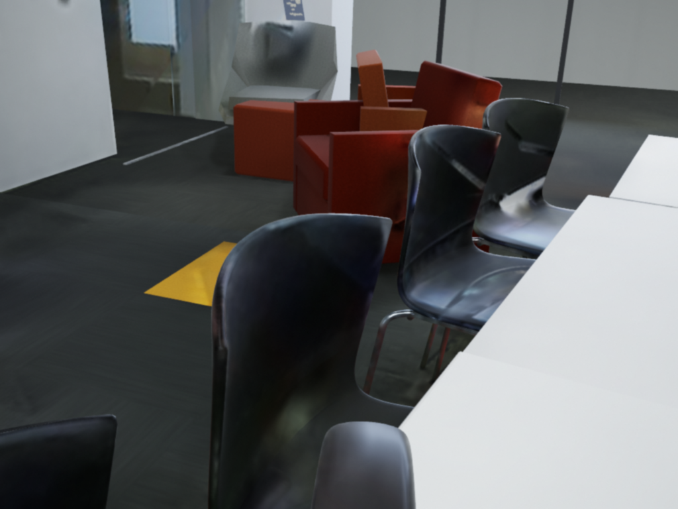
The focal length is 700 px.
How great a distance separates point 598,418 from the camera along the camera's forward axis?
688mm

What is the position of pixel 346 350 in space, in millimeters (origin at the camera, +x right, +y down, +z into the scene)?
(12, 156, 1140)

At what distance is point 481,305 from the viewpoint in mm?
1539

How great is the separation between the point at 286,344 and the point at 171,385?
115.5cm

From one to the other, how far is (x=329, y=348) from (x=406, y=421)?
43.1 centimetres

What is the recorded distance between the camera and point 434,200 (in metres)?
1.671

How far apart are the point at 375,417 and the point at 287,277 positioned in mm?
311

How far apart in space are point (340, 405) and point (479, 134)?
34.22 inches

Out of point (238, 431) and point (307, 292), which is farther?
point (307, 292)

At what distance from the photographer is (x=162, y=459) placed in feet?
5.681

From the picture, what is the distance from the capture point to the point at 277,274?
3.131ft

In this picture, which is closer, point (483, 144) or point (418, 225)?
point (418, 225)

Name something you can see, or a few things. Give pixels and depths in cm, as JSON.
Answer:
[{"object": "chair", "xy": [460, 155], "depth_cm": 171.5}]

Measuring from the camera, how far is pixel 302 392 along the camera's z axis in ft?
3.517

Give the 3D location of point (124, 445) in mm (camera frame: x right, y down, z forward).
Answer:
(-543, 483, 1780)

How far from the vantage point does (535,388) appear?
0.736 meters

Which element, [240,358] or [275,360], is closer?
[240,358]

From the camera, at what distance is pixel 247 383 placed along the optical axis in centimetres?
89.7
